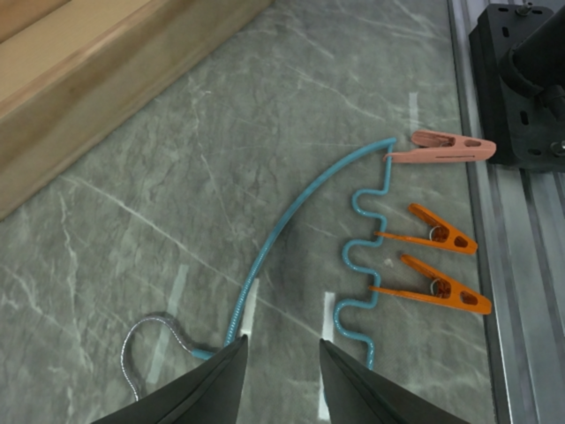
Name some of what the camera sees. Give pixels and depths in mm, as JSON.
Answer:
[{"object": "blue hanger", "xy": [445, 152], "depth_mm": 144}]

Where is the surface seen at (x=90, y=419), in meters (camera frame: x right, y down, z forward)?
(-0.142, 0.153, 0.126)

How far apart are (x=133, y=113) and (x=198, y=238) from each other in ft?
0.55

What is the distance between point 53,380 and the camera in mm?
133

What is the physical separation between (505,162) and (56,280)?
0.42 metres

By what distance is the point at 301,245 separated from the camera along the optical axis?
153 millimetres

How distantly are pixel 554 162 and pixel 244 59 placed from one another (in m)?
0.32

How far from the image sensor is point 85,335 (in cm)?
14.0

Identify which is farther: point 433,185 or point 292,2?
point 292,2

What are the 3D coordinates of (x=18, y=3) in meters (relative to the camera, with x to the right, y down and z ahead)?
(-0.331, -0.261, 0.214)

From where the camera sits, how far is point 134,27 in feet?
0.50

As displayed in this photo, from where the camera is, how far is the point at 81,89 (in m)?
0.15

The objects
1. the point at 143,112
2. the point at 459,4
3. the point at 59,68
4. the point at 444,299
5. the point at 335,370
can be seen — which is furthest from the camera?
the point at 459,4

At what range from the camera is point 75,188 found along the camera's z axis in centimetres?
17.4

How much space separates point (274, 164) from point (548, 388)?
272 millimetres

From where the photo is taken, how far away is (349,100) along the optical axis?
0.19 m

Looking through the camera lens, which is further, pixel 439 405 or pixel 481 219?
pixel 481 219

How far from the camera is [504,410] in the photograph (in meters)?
0.12
